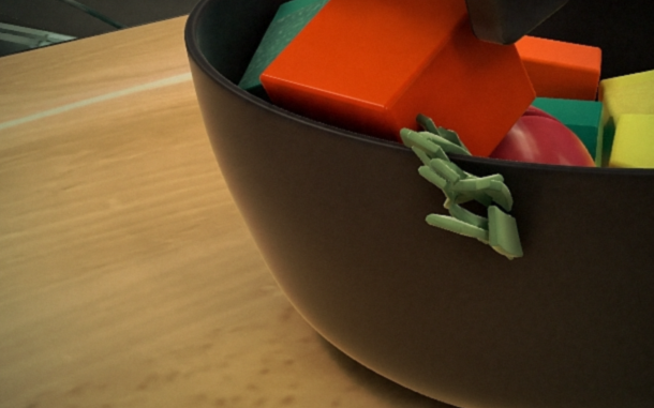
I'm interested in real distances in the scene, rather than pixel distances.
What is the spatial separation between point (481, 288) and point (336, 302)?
0.123ft

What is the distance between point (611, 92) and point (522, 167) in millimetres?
119

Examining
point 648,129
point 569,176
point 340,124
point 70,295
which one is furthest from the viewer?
point 70,295

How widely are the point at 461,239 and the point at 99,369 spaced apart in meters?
0.098

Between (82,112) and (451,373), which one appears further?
(82,112)

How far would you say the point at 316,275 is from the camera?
31.2 centimetres

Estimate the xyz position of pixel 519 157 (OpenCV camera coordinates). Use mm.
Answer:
(36, -9, 306)

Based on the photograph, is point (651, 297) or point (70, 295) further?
point (70, 295)

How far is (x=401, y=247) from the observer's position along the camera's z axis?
28.9 cm

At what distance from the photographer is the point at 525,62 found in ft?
1.260

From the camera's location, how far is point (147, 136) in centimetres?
46.8

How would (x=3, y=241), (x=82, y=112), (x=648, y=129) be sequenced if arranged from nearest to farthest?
(x=648, y=129) → (x=3, y=241) → (x=82, y=112)

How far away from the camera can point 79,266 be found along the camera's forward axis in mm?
389

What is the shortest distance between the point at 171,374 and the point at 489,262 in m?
0.088

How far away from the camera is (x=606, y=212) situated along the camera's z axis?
0.271 metres

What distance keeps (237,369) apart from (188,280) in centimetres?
4.5

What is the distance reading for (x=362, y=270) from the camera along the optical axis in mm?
299

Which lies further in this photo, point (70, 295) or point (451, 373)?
point (70, 295)

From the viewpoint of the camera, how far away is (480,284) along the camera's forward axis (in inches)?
11.25

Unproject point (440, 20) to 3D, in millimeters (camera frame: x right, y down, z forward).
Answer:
(20, -32, 289)

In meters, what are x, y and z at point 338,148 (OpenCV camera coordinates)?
(0.002, -0.010, 0.285)

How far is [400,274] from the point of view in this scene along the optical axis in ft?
0.963

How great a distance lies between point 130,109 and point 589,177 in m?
0.244
